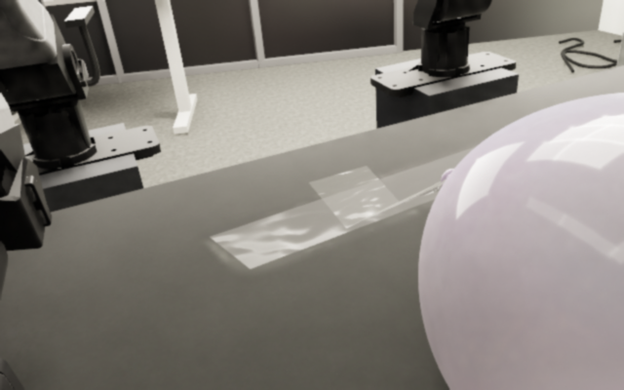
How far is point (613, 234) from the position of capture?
16.6cm

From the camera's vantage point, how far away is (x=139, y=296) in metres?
0.384

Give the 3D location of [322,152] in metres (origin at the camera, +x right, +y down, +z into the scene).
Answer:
(0.011, -0.044, 0.562)

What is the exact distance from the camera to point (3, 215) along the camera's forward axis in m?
0.294

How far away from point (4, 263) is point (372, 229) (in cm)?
25.6

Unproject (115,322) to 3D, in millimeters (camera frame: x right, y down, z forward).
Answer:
(-131, 85, 363)

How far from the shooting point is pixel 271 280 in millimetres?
388

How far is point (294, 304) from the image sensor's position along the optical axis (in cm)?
36.3

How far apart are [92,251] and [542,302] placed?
0.365 meters

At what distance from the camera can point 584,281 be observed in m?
0.167

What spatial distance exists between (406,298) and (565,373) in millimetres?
191

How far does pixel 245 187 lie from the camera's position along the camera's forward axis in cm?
51.0

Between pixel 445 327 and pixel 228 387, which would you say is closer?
pixel 445 327

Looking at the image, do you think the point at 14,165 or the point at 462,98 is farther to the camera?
the point at 462,98

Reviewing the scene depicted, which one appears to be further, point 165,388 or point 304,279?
point 304,279

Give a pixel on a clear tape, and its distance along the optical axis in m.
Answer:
(430,190), 0.327 m

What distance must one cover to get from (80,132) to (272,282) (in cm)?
32.6

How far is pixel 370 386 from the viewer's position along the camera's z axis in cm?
30.0
